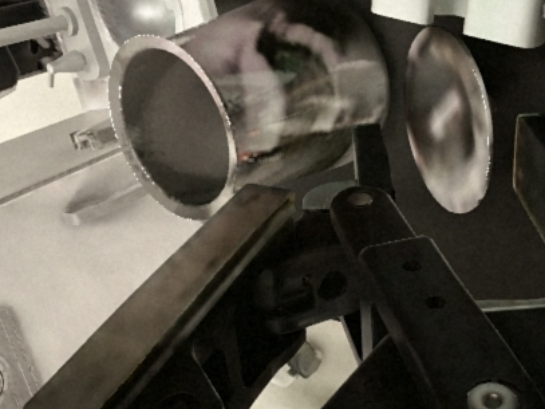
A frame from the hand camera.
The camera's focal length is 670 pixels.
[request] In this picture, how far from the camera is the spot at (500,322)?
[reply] It's roughly 9.6 cm from the lens.
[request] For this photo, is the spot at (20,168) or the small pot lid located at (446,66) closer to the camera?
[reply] Pretty sure it's the small pot lid located at (446,66).
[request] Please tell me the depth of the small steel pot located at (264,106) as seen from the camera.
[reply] The small steel pot located at (264,106) sits about 18.0 cm away.
